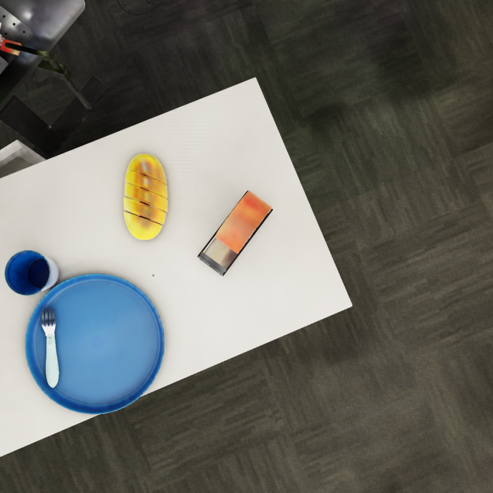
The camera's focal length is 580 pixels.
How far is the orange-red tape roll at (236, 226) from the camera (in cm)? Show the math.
Physical size ≈ 14.6 cm
Edges: (209, 266), (260, 198)
Size in pixels = √((260 - 209)² + (266 - 198)²) = 85 px
Distance from the camera = focal length · physical size / size in pixels = 580 · 14.6 / 85 = 99.6 cm
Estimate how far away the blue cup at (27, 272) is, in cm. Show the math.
Physical size ≈ 8.3 cm
Edges: (6, 282), (52, 261)
Size in pixels = √((52 - 6)² + (282 - 261)²) = 51 px
Distance from the camera = focal length · physical size / size in pixels = 580 · 8.3 / 51 = 94.4 cm
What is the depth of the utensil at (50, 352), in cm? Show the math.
Physical size ≈ 13.9 cm
Edges: (47, 308), (53, 387)
Size in pixels = √((53 - 47)² + (387 - 308)²) = 79 px
Distance from the camera = focal length · physical size / size in pixels = 580 · 13.9 / 79 = 102.1 cm
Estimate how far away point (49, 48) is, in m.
1.186
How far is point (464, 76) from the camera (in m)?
2.188
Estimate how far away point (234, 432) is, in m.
2.075
